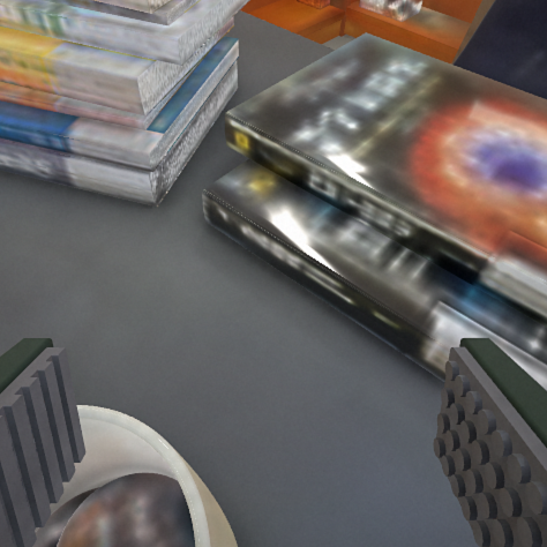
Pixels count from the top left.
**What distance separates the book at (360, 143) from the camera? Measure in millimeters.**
255mm

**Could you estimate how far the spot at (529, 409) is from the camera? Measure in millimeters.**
53mm

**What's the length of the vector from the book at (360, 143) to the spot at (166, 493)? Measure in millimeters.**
207mm

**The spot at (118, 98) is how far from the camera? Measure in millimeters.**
264mm

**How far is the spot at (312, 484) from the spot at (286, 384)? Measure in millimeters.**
47mm

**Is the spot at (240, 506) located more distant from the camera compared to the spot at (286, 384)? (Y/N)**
N

